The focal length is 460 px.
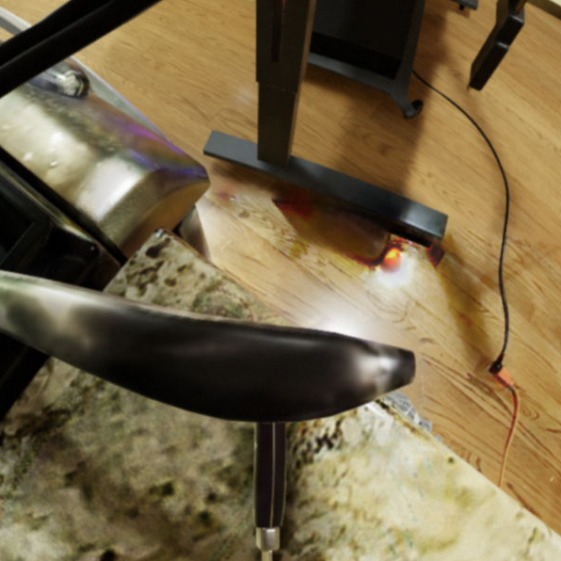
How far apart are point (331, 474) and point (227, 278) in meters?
0.112

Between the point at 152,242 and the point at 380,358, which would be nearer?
the point at 380,358

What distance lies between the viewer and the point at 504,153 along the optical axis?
134.5 centimetres

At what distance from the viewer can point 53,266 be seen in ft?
0.699

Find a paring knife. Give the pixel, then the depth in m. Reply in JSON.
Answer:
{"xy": [276, 466], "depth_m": 0.189}

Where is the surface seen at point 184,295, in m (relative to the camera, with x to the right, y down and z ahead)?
(-0.048, 0.007, 0.226)

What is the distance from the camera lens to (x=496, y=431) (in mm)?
1134

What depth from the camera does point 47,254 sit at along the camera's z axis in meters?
0.223

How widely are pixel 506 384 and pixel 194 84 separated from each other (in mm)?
1282

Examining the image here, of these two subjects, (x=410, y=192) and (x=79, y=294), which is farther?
(x=410, y=192)

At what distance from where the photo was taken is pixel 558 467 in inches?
44.17

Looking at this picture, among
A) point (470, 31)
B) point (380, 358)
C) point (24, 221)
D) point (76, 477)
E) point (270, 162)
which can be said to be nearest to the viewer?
point (380, 358)

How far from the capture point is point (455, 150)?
1.331 metres

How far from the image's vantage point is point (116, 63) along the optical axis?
4.444ft

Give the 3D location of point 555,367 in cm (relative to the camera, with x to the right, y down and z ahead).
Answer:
(83.0, 25.0, 119.0)

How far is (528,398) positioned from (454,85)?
1029mm

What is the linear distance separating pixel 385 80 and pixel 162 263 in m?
1.252

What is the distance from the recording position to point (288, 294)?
1.185 m
